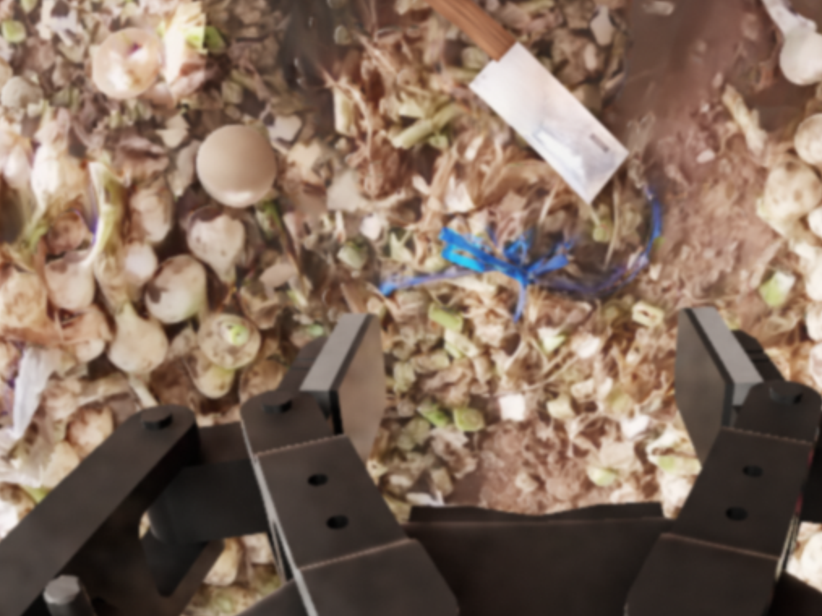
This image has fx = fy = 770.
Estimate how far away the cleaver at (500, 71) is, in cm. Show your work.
Physical size ≈ 4.8 cm
Opposite edges: (478, 95), (523, 48)
Size in pixels = √((523 - 478)² + (95 - 48)²) = 65 px
Distance from the camera = focal length × physical size / size in pixels = 770 × 4.8 / 65 = 56.9 cm
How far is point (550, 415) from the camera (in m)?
0.656
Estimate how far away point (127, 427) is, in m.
0.104
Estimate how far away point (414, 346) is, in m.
0.643
